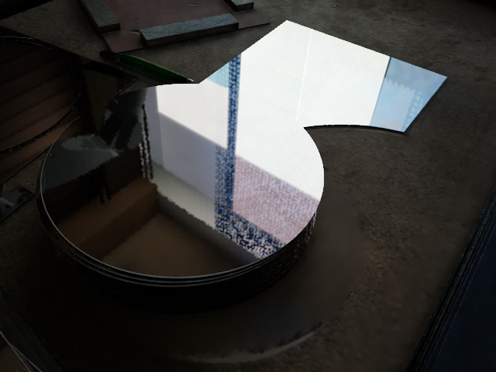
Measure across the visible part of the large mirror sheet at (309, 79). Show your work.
Physical size ≈ 31.7 cm
Edges: (239, 54), (416, 117)
Size in the image = √((416 − 239)² + (117 − 54)²) = 188 px
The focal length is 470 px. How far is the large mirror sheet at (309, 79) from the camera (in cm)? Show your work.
Depth = focal length × physical size ÷ size in the image = 470 × 31.7 ÷ 188 = 79.2 cm
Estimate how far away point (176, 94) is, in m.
0.622
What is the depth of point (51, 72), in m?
0.752
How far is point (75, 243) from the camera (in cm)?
44.5
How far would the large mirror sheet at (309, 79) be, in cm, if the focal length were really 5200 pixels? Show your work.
Depth = focal length × physical size ÷ size in the image = 5200 × 31.7 ÷ 188 = 876.8 cm
